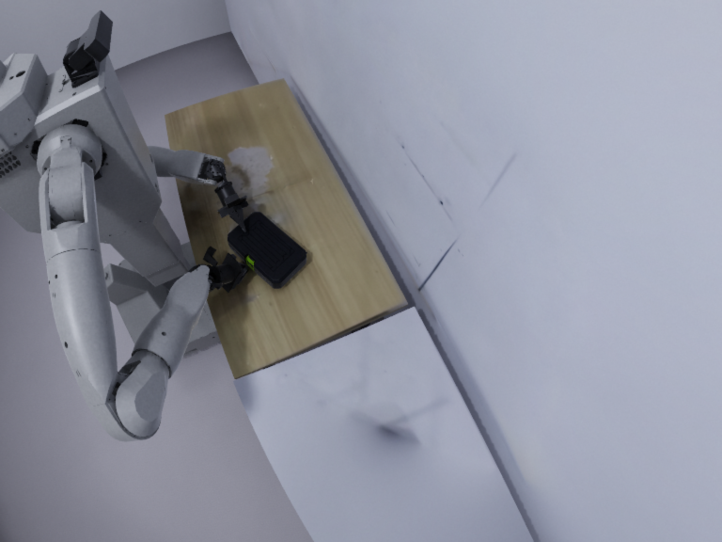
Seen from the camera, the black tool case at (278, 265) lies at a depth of 104 cm.
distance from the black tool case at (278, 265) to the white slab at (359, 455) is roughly 62 cm
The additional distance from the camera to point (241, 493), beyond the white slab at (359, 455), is 50 cm.
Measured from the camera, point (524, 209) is 55 cm away.
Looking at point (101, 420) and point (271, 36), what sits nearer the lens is point (101, 420).
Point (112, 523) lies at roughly 118 cm from the camera.
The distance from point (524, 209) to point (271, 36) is 171 cm.
